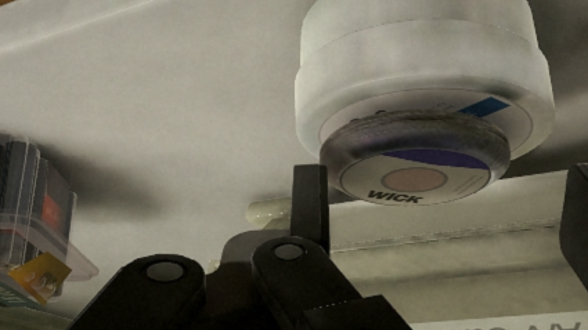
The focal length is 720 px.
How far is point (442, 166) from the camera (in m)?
0.156
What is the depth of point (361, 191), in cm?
17.0
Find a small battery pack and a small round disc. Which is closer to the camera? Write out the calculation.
Small battery pack: at (4, 221), depth: about 21.2 cm
Small round disc: at (425, 148), depth: about 14.8 cm
Comparison: 14.8 < 21.2
Closer: small round disc
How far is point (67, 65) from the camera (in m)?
0.194
